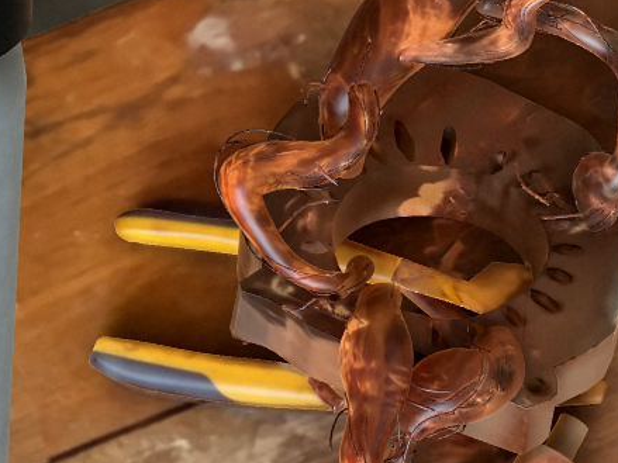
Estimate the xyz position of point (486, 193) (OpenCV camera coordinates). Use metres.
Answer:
(0.056, -0.012, 0.985)

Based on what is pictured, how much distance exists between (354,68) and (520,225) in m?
0.089

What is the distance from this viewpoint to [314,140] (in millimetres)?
982

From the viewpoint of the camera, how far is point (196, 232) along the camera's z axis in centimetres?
99.8

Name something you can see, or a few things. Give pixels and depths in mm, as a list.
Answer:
- brown stator core (396,121): 988 mm

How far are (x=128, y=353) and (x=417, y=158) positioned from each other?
0.110 meters

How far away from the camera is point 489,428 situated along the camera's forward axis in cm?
94.8

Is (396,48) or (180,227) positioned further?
(180,227)

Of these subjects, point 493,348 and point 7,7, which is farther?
point 493,348

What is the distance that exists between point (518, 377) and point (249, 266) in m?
0.095

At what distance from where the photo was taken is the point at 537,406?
0.933 metres

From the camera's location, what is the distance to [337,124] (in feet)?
3.078

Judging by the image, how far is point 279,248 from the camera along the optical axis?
0.930m

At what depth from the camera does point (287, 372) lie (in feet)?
3.227

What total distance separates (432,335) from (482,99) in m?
0.087

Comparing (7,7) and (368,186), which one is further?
(368,186)

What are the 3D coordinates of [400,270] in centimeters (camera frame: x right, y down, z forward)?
(2.9, 1.2, 97.9)

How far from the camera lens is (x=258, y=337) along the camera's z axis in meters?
0.965
